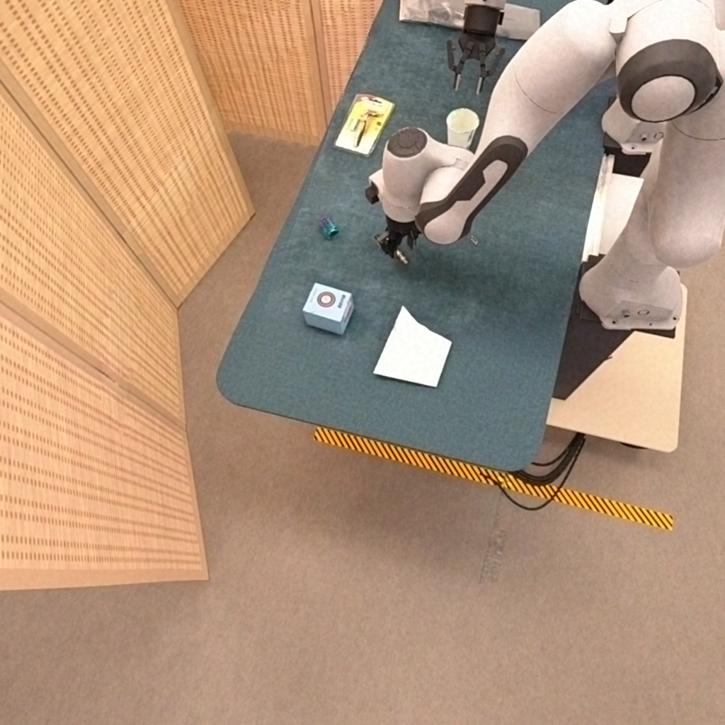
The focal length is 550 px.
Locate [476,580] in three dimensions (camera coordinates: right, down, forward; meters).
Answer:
(0.357, 0.685, 1.737)

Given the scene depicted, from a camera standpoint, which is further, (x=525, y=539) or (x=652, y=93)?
(x=525, y=539)

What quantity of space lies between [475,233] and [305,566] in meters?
1.153

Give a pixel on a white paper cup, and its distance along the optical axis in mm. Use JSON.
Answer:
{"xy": [462, 121], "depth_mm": 1391}

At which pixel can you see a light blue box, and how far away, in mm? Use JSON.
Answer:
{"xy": [327, 316], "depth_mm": 1189}

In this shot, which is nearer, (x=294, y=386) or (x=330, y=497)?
(x=294, y=386)

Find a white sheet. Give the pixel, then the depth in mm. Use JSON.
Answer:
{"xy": [410, 350], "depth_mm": 1190}

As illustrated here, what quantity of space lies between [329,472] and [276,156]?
54.49 inches

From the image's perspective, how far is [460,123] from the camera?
139.7 cm

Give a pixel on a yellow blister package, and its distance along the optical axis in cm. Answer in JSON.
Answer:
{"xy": [357, 137], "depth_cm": 144.7}

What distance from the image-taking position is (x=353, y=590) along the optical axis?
1.740 m

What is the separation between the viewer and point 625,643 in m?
1.655

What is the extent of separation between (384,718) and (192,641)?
621mm

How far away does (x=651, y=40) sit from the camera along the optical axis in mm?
649

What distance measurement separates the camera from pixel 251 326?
126.6cm

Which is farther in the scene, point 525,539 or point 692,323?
point 692,323

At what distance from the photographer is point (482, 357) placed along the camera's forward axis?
3.986 feet

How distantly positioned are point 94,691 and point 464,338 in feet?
5.042

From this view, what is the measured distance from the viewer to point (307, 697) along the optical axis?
1638 millimetres

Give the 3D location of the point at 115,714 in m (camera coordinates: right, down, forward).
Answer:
(-0.735, 1.047, 1.644)

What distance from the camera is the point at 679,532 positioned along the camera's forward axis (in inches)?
69.40
